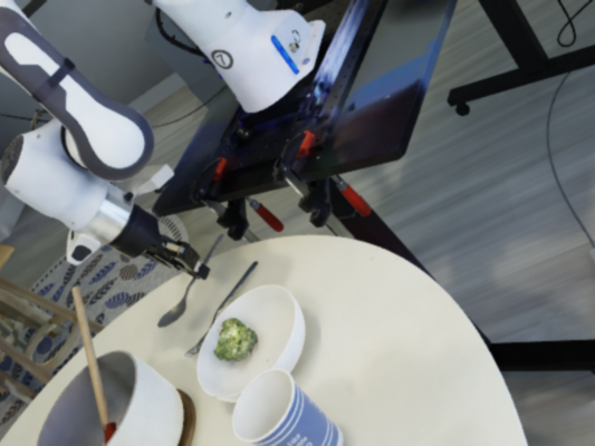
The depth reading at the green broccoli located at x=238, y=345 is nine hundred eighty-four millimetres.
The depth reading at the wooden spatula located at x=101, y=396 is one thousand seven millimetres.
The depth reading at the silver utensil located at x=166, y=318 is one thousand one hundred fifteen millimetres.
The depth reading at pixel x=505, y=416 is six hundred ninety-two millimetres.
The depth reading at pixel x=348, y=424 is eight hundred fifteen millimetres.
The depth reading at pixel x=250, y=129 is one thousand two hundred seventy-four millimetres.
